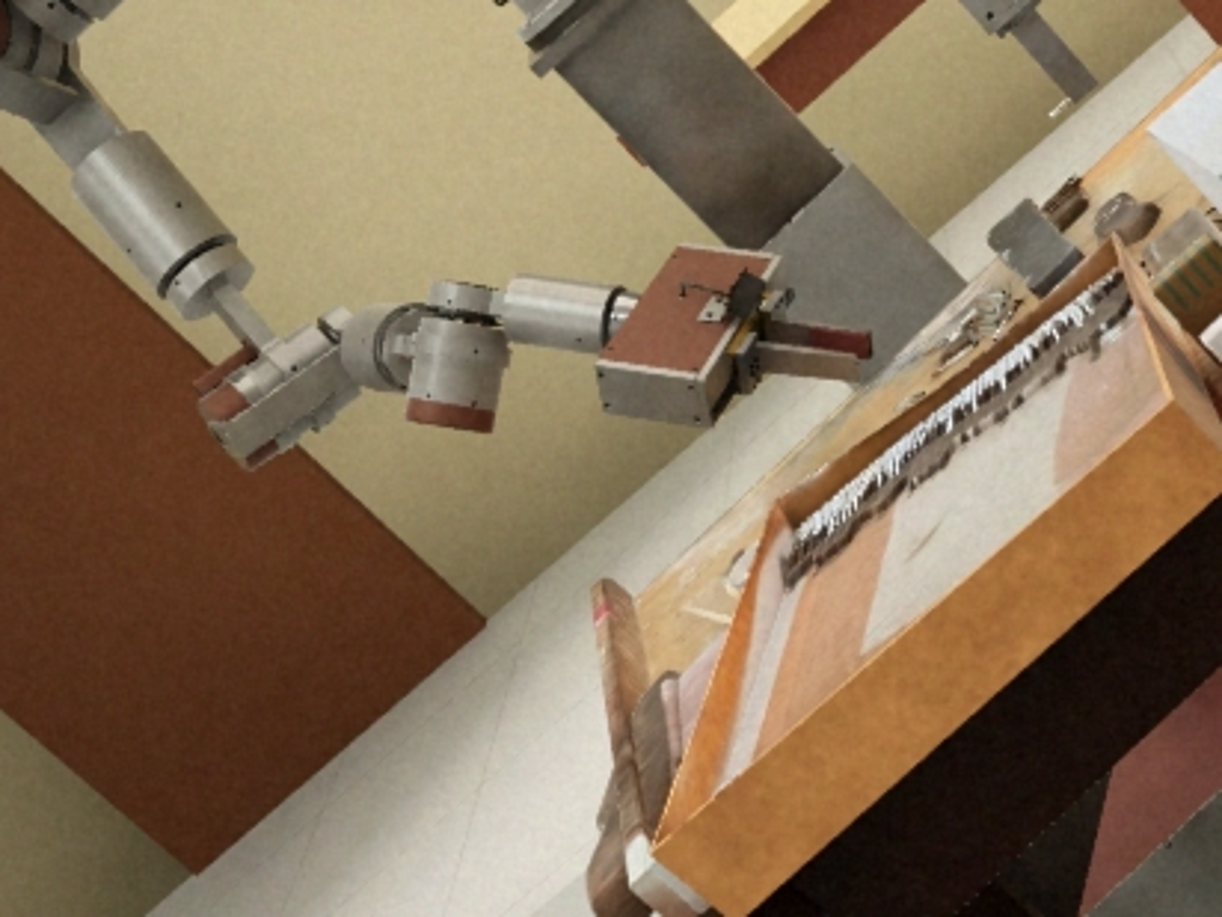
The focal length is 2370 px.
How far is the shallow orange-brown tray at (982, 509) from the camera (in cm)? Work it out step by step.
True size ≈ 36.5 cm
Edges: (673, 785), (1182, 332)
Size in pixels = √((1182 − 673)² + (785 − 332)²) = 681 px
Distance from the camera = focal length × true size ÷ size in pixels = 2370 × 36.5 ÷ 681 = 127.0 cm
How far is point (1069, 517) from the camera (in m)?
1.179
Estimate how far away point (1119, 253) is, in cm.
139.5
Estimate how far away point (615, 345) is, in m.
1.648
